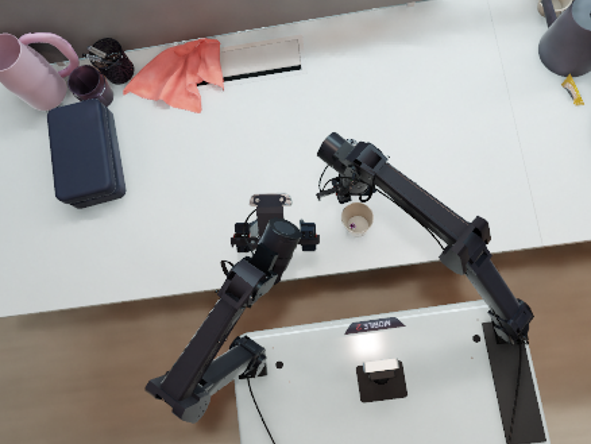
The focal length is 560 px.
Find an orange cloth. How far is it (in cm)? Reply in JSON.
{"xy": [176, 76], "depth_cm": 152.6}
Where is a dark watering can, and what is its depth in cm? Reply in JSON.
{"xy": [574, 37], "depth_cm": 130.5}
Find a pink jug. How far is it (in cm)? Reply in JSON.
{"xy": [16, 72], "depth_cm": 139.1}
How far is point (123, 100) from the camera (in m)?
1.56
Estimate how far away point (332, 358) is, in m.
1.34
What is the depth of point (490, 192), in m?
1.38
